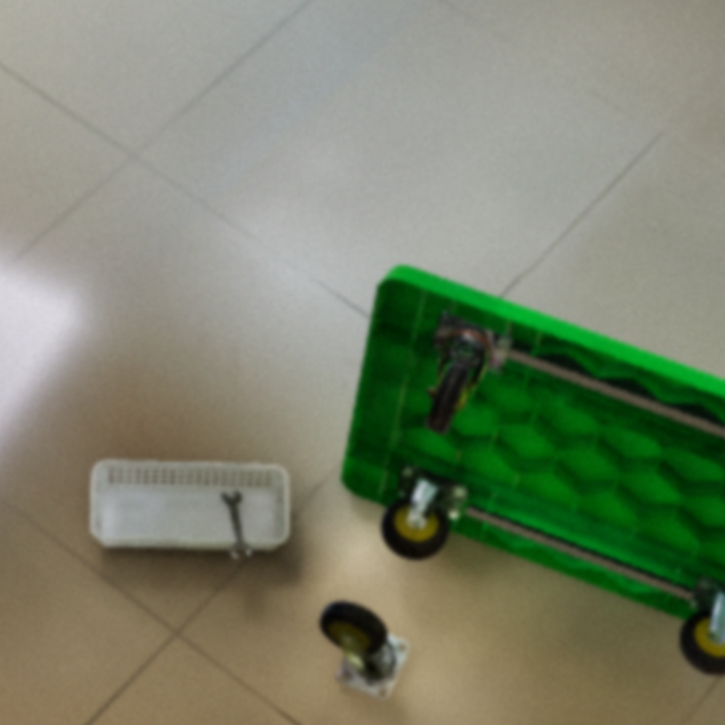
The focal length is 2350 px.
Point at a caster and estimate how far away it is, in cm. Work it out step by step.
Position in the image: (468, 341)
Edges: (440, 432), (477, 324)
Span in pixels = √((477 - 440)² + (432 - 324)²) = 114 px
Real span ≈ 14.6 cm
Depth = focal length × real span / span in pixels = 2350 × 14.6 / 114 = 301.0 cm
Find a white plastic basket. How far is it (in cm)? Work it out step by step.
Position in the image: (187, 505)
Edges: (90, 502), (288, 507)
Span in pixels = √((288 - 90)² + (507 - 502)²) = 198 px
Real span ≈ 27.9 cm
Depth = focal length × real span / span in pixels = 2350 × 27.9 / 198 = 331.1 cm
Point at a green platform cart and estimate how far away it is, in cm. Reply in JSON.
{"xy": [527, 455], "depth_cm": 318.3}
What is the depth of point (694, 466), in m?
3.058
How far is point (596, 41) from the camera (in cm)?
388.6
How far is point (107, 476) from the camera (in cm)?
333.3
